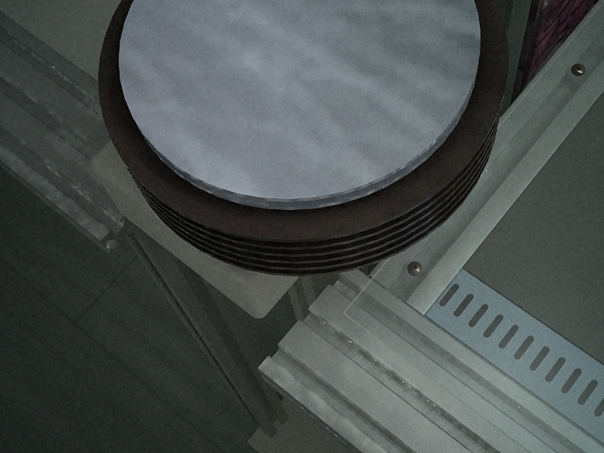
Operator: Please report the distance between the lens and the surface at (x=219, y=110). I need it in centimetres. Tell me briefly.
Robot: It's about 44.4 cm away.
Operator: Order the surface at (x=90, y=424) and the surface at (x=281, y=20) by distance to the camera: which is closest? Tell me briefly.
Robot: It's the surface at (x=281, y=20).
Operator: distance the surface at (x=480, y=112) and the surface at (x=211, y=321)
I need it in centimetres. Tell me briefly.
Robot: Somewhere around 45.9 cm.
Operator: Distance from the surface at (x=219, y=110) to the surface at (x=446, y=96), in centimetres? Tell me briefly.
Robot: 11.3 cm or so.
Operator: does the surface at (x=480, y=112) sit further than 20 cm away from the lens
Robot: Yes
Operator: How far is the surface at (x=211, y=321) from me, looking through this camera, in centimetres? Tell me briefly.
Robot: Close to 83.0 cm.
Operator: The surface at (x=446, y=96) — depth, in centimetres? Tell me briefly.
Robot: The camera is 42.2 cm from the surface at (x=446, y=96).
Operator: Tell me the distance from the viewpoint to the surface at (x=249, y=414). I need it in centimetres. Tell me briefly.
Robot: 120.7 cm.
